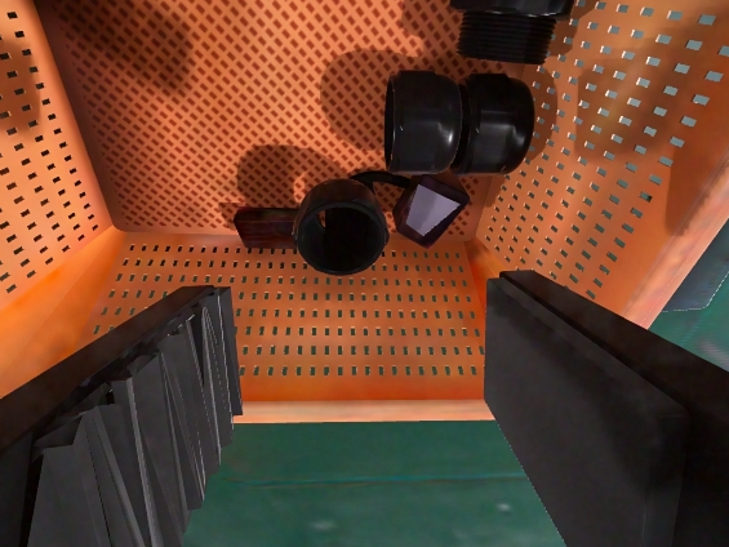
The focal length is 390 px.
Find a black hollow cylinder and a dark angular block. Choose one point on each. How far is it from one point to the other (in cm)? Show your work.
Black hollow cylinder: pixel (372, 231), depth: about 18.6 cm
Dark angular block: pixel (413, 214), depth: about 18.4 cm
Offset across the image: about 2.1 cm
Depth offset = 18.6 - 18.4 = 0.2 cm
Distance = sqrt(offset across the image^2 + depth offset^2) = sqrt(2.1^2 + 0.2^2) = 2.1 cm
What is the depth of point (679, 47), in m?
0.11
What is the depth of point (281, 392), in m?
0.16
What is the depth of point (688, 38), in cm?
10.8
